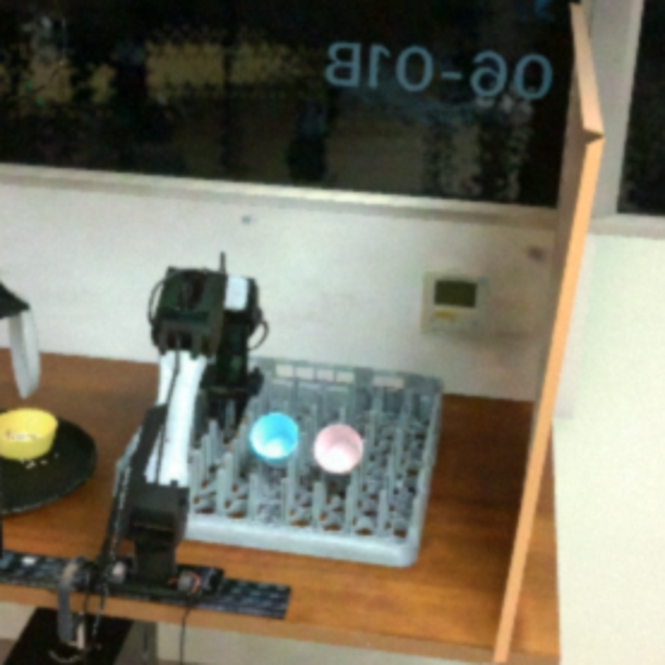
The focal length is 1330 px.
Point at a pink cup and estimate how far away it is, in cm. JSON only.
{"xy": [332, 457], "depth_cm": 220.4}
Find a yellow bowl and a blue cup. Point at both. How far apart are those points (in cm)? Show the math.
Yellow bowl: at (42, 423), depth ~ 240.5 cm
Blue cup: at (282, 430), depth ~ 220.8 cm
Gap in the image plane ~ 43.7 cm
Depth gap = 240.5 - 220.8 = 19.7 cm
Distance = sqrt(gap in the image plane**2 + depth gap**2) = sqrt(43.7**2 + 19.7**2) = 47.9 cm
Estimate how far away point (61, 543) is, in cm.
210.3
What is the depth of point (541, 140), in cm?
248.2
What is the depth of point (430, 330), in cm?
260.2
